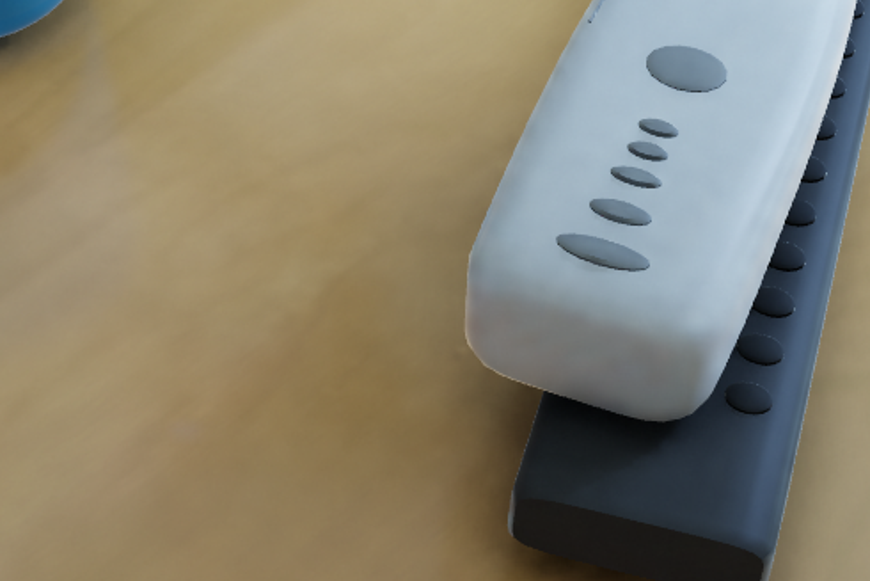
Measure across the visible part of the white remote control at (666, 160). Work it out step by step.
Actual size ~ 5.2 cm
Edge pixels: (534, 109), (790, 208)
Size in the image = sqrt((790 - 534)**2 + (208 - 109)**2) = 274 px
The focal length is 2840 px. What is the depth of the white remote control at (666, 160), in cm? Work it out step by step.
Distance = focal length * actual size / size in the image = 2840 * 5.2 / 274 = 53.9 cm
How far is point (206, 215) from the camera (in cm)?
59.5
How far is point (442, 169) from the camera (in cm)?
60.7
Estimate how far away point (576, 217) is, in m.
0.520
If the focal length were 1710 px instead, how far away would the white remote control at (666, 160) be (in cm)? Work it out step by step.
Distance = focal length * actual size / size in the image = 1710 * 5.2 / 274 = 32.5 cm
